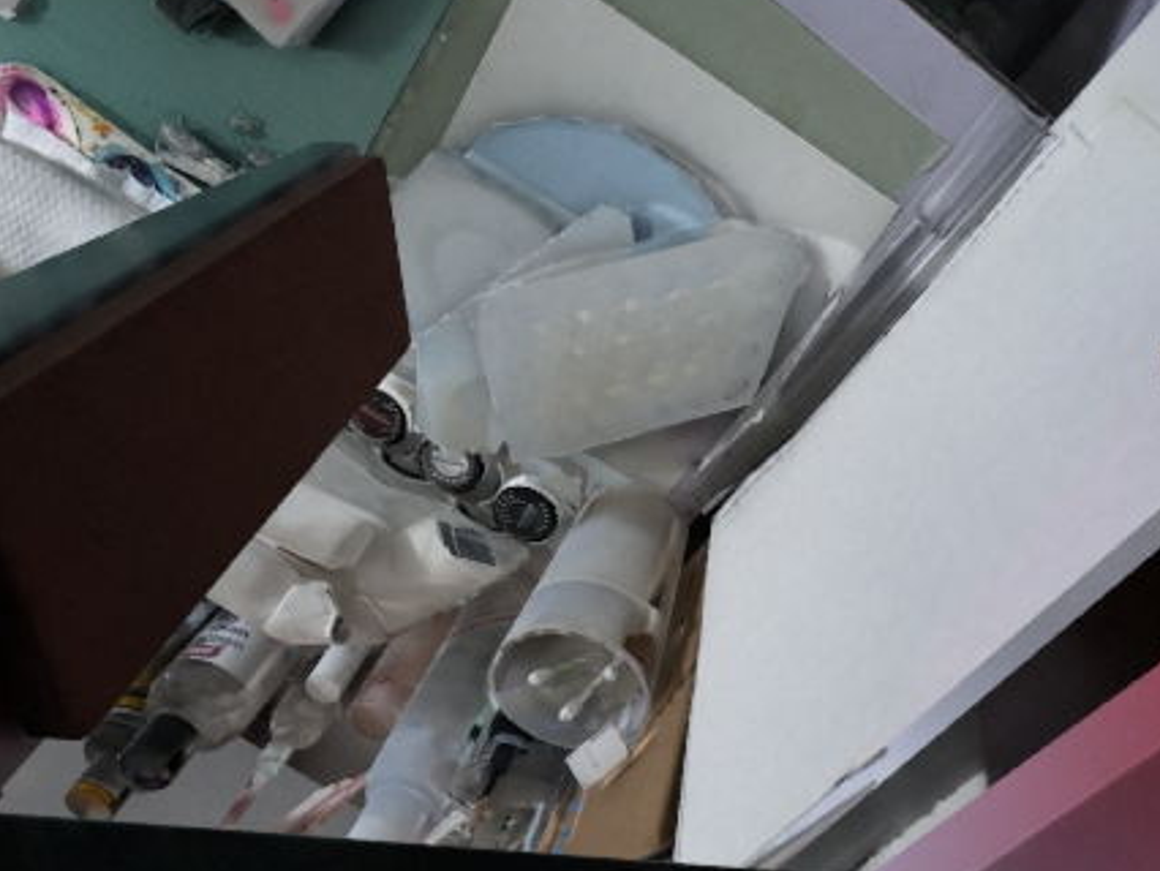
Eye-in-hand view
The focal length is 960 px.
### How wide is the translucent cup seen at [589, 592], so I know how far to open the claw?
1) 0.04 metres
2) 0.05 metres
2

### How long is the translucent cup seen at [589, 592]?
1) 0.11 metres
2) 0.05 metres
1

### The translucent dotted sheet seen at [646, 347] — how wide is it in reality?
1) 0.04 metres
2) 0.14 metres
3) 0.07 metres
3

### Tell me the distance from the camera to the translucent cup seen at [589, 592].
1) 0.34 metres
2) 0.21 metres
1

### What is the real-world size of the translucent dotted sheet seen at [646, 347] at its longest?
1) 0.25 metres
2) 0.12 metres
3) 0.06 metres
2

